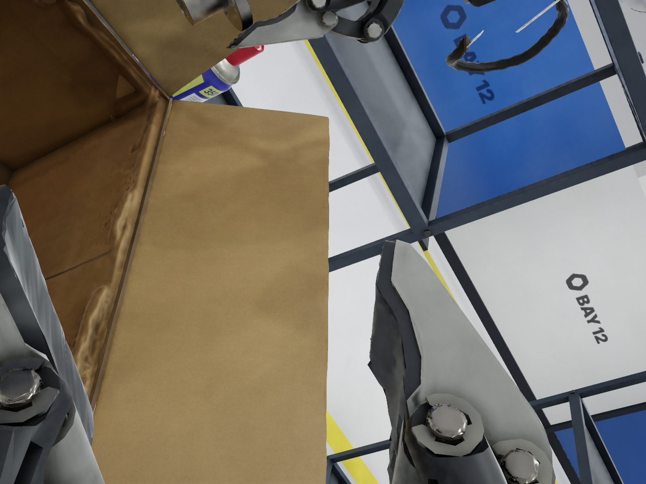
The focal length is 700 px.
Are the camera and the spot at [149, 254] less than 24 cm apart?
no
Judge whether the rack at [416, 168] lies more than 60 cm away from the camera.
yes
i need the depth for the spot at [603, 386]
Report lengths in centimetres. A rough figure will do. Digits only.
163
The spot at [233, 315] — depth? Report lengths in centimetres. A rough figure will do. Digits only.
40
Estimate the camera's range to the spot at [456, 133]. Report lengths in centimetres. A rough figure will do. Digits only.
133
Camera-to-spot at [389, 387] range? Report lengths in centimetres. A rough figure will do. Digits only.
12
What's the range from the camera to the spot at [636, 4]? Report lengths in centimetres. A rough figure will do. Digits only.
48
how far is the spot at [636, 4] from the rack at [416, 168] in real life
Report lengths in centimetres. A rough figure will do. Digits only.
68
